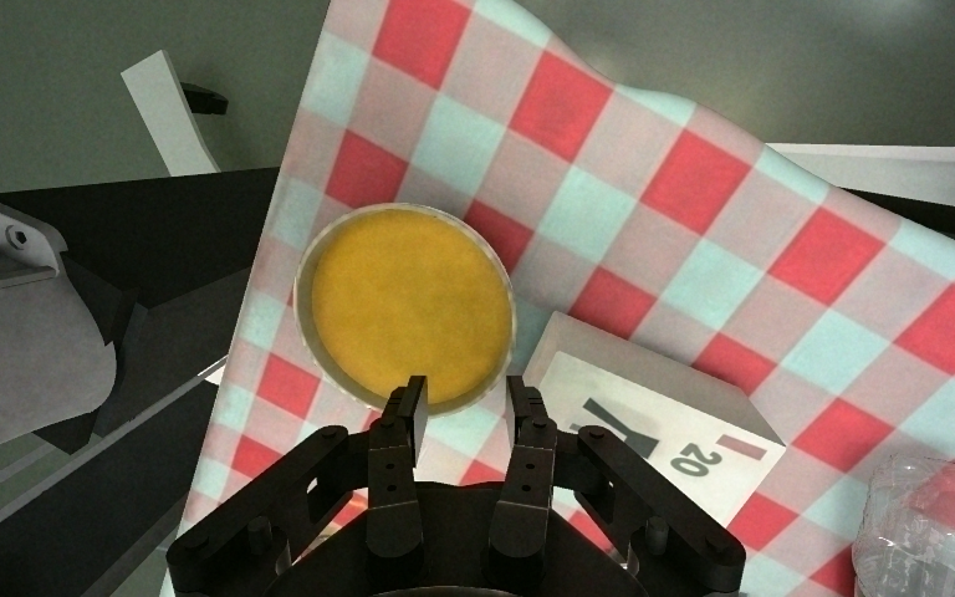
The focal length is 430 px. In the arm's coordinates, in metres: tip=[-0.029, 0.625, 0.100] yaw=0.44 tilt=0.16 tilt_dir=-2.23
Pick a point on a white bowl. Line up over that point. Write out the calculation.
White bowl: pixel (331, 230)
Where the gripper would land: (480, 356)
Offset right in the picture ~ -0.070 m
Offset up in the picture ~ 0.066 m
Picture right, in the arm's axes = (cos(yaw), sin(yaw)) = (cos(0.44), sin(0.44)) = (0.905, 0.426)
Picture up, in the arm's axes = (-sin(yaw), cos(yaw)) = (-0.426, 0.905)
Move = offset right * picture right + offset up * picture up = -0.070 * (0.905, 0.426) + 0.066 * (-0.426, 0.905) = (-0.091, 0.030) m
Target = tip + move = (-0.029, 0.625) + (-0.091, 0.030) = (-0.120, 0.655) m
Distance to move = sqrt((-0.091)**2 + 0.030**2) = 0.096 m
Already lined up (within 0.02 m)? 0.096 >= 0.02, so no
